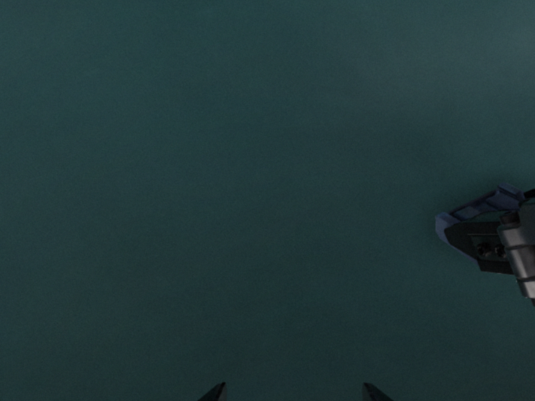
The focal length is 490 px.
how far r the fingers from the spot at pixel (377, 306)
Options: 4.9 inches | 14.7 inches | 8.5 inches | 2.9 inches
4.9 inches
how far forward must the claw go to be level with the spot at pixel (500, 341)
Options: 4.6 inches | 7.5 inches | 12.2 inches | 2.9 inches
4.6 inches
Should the TCP slide left or right to align with the spot at pixel (500, 341)?
Options: right | left
right
